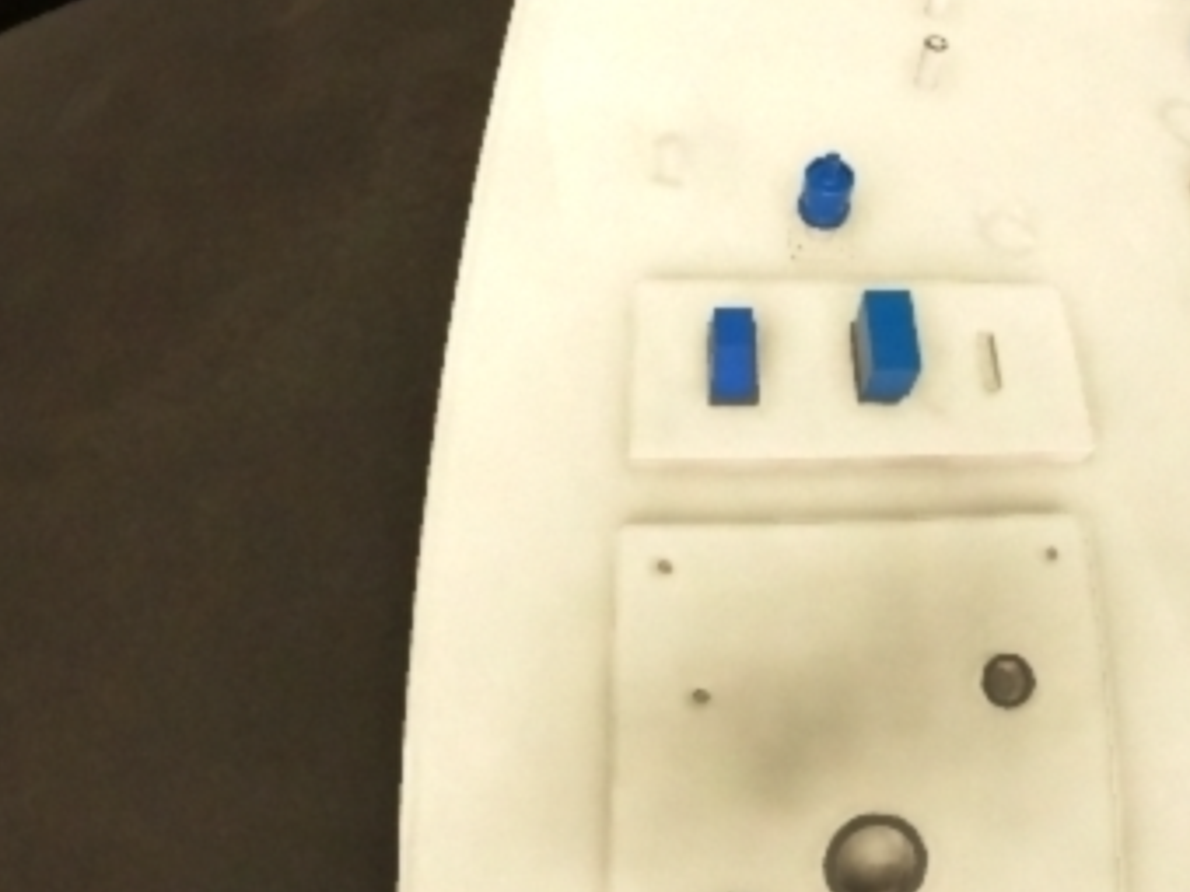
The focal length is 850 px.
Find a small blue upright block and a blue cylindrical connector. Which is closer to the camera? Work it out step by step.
Small blue upright block: pixel (722, 330), depth ≈ 19.2 cm
Blue cylindrical connector: pixel (820, 211), depth ≈ 21.8 cm
Compare the depths: 19.2 < 21.8
Closer: small blue upright block
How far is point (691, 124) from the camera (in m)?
0.257
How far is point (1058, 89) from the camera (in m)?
0.268
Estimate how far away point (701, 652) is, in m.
0.174
